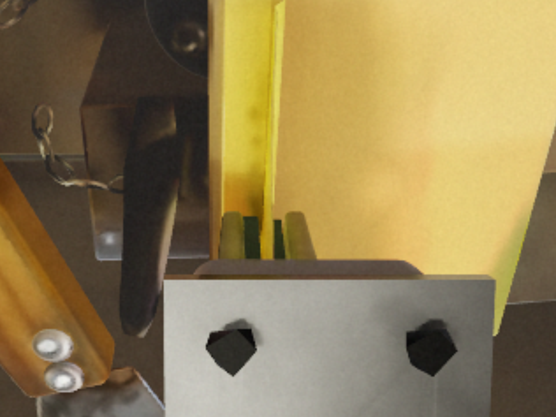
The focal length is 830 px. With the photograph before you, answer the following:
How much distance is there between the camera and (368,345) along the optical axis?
6.9 cm

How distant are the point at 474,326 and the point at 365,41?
0.113m

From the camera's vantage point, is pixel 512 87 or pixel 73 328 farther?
pixel 73 328

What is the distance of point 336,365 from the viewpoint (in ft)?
0.227

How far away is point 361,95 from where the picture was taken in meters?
0.180

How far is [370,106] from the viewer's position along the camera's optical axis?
0.182m

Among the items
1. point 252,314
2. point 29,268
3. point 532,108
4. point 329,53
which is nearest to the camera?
point 252,314

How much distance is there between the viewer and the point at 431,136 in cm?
19.1

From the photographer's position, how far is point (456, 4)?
0.176 meters

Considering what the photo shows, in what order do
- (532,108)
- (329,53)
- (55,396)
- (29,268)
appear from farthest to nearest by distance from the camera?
(55,396) → (29,268) → (532,108) → (329,53)

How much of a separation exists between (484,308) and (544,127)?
14.1cm

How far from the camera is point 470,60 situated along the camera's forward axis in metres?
0.184

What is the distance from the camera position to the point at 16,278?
23.0cm

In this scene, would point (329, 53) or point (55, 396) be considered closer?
point (329, 53)

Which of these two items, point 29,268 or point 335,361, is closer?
point 335,361

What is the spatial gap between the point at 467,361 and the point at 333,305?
0.012m

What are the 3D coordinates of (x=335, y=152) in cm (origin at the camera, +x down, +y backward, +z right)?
(-1.2, -18.5, 1.2)

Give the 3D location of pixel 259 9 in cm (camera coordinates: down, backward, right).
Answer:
(-3.8, -16.0, -0.4)

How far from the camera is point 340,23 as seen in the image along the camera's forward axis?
0.170 metres

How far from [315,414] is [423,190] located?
0.134 m

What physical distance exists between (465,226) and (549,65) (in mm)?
42

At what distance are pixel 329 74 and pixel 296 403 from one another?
114 millimetres

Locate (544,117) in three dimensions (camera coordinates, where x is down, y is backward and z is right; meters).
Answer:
(-0.021, -0.199, 0.062)
